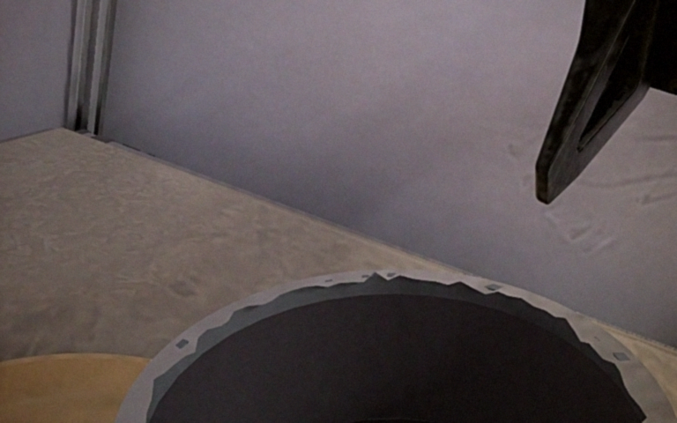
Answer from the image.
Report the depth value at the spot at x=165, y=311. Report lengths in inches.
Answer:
Close to 15 inches.
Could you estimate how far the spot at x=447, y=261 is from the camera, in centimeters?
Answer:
The camera is 64 centimeters from the spot at x=447, y=261.
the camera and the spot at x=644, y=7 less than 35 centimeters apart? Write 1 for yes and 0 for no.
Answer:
1
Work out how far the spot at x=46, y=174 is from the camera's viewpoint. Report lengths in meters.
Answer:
Its depth is about 0.52 meters.
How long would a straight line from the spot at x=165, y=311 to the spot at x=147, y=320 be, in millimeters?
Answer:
The distance is about 15 millimeters.
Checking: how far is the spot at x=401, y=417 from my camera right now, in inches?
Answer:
Roughly 3 inches from the viewpoint.
